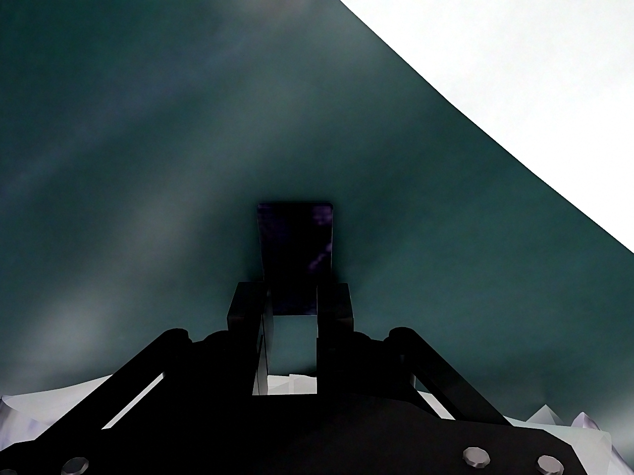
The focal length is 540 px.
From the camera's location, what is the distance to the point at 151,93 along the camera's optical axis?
0.346 ft

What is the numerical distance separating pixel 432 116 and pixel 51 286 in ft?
0.35

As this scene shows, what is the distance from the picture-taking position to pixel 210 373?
108mm

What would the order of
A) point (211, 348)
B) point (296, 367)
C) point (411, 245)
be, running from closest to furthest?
point (211, 348) < point (411, 245) < point (296, 367)

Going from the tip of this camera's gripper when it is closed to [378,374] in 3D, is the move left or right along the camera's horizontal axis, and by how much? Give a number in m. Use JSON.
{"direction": "right", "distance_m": 0.018}

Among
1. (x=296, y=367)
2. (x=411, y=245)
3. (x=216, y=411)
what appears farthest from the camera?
(x=296, y=367)

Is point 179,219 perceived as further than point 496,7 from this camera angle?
Yes

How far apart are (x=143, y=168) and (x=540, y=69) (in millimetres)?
83

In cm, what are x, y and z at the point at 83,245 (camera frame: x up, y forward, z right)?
(-0.2, 13.4, -5.8)

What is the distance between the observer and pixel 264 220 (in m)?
0.13

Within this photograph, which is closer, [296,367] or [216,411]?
[216,411]

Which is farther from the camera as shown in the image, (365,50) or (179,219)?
(179,219)

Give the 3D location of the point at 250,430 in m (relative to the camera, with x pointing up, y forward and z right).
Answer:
(-0.031, 0.087, -0.011)

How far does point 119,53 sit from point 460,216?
8.2 cm

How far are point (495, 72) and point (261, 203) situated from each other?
0.06m

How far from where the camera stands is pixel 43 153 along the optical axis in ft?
0.38

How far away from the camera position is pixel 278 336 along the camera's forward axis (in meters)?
0.16

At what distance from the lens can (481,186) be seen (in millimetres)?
123

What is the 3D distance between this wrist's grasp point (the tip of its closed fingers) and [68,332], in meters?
0.07

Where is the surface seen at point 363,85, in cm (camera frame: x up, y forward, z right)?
(2.9, 10.5, 0.9)

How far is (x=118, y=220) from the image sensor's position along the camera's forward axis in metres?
0.13

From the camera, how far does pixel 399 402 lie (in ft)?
0.30

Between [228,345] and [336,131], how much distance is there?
0.164ft

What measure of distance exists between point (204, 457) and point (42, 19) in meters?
0.08

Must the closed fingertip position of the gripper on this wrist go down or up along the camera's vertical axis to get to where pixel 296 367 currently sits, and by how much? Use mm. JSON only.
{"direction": "down", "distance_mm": 25}

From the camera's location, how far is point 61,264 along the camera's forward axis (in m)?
0.14

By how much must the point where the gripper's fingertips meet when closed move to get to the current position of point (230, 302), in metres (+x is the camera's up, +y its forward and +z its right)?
(-0.001, 0.003, -0.018)
